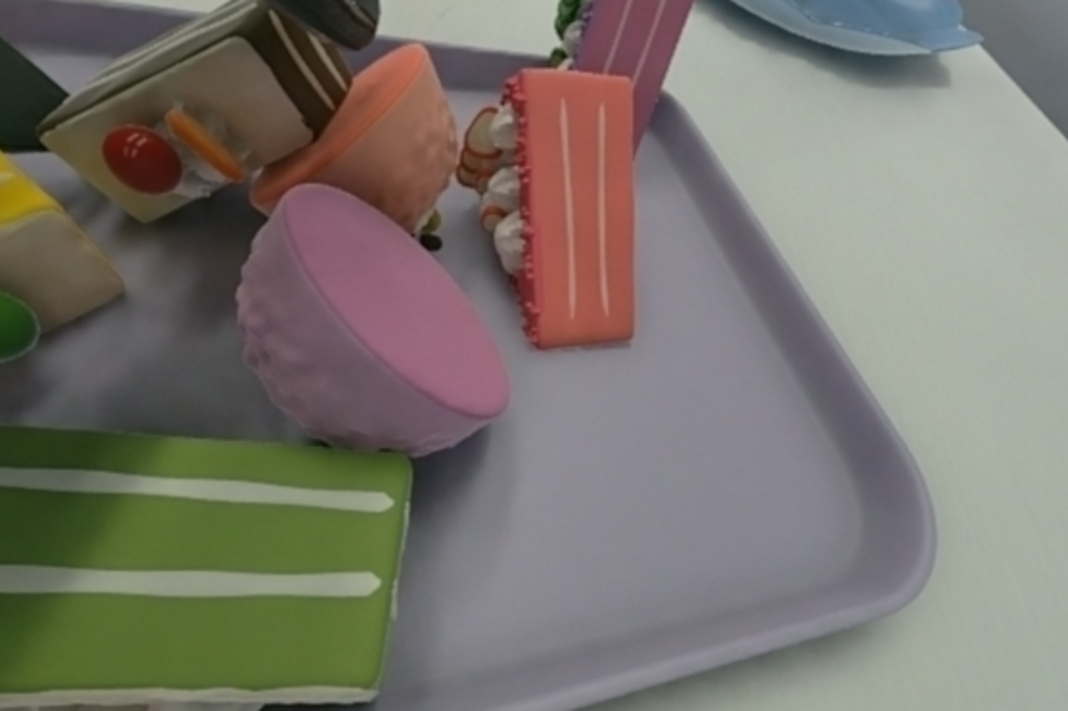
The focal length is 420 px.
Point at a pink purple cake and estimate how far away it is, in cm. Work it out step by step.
Location: (424, 380)
Edges: (257, 234), (461, 438)
Size in the image = √((461 - 257)² + (438 - 234)²) = 288 px
Physical size ≈ 4.7 cm
Depth = focal length × physical size / size in the image = 420 × 4.7 / 288 = 6.9 cm
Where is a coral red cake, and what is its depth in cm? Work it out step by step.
Location: (551, 209)
Edges: (544, 69), (544, 352)
Size in the image = 352 - 69 = 283 px
Physical size ≈ 7.3 cm
Depth = focal length × physical size / size in the image = 420 × 7.3 / 283 = 10.8 cm
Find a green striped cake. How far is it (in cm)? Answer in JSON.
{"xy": [100, 596], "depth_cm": 5.4}
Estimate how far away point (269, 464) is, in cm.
6.8
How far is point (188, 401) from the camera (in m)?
0.098
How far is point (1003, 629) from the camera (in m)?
0.112
